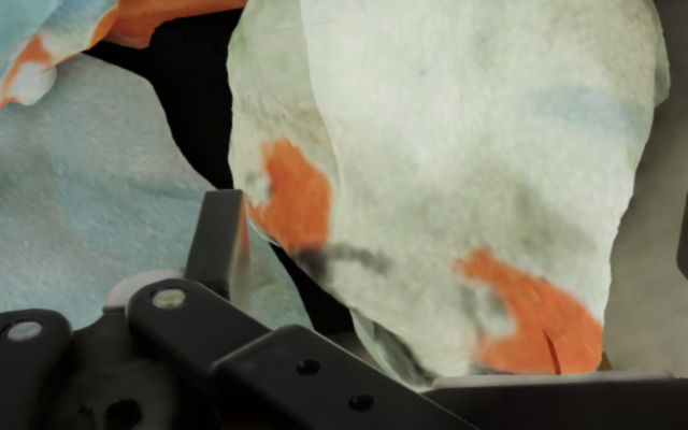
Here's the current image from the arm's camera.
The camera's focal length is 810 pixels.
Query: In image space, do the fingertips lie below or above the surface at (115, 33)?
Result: below
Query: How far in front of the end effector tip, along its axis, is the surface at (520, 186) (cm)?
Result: 0.9 cm
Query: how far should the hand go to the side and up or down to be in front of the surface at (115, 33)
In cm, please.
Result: left by 8.2 cm, up by 1.9 cm
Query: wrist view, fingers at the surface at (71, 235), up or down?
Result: down
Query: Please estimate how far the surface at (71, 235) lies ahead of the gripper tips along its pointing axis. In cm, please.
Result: 5.6 cm
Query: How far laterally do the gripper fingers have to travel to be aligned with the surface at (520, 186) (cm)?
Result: right by 1.7 cm
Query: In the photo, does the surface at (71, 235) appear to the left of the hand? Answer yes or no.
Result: yes
